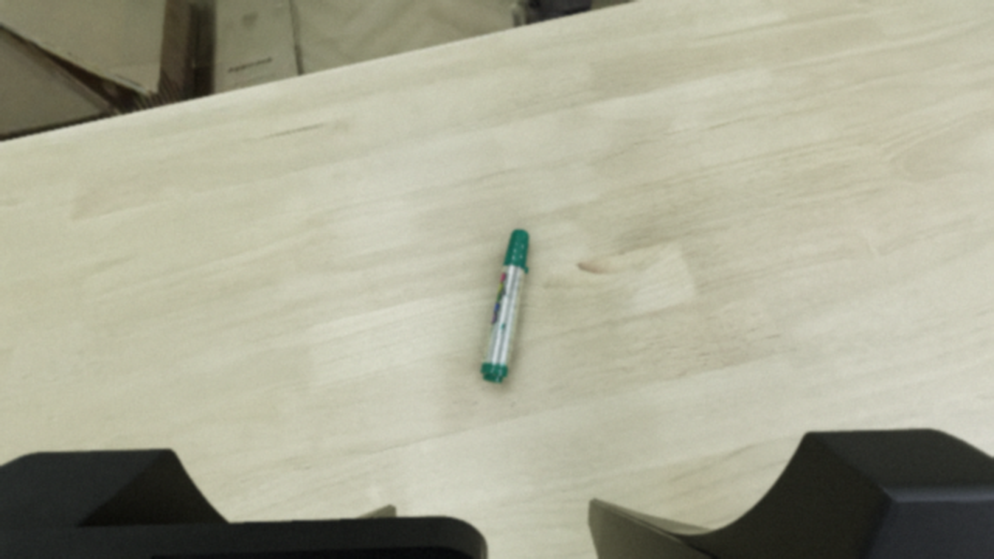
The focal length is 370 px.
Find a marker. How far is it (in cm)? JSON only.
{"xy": [503, 311], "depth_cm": 26.5}
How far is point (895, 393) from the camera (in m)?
0.250
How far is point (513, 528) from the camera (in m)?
0.236
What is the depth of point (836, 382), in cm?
25.4
